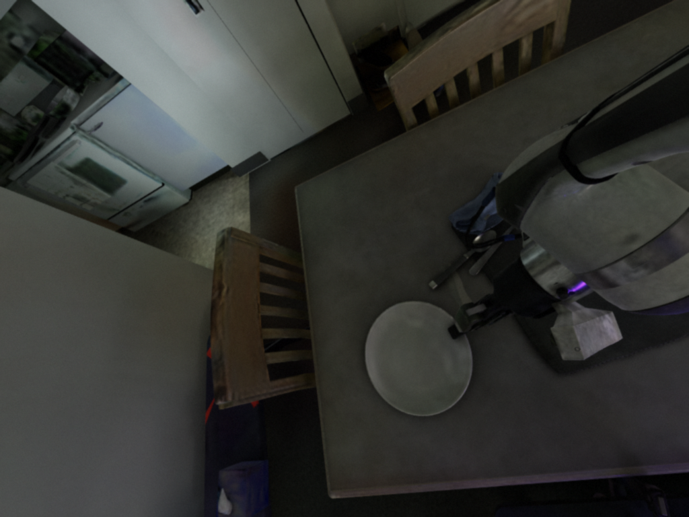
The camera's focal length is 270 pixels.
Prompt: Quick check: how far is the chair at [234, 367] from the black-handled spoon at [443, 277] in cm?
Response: about 46.2cm

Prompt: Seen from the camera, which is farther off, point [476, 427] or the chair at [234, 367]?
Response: the chair at [234, 367]

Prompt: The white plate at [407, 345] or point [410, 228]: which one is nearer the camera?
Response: the white plate at [407, 345]

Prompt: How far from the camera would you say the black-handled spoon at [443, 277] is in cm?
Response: about 54.8cm

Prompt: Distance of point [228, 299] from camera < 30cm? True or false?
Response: false

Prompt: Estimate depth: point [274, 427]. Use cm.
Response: about 139.3cm

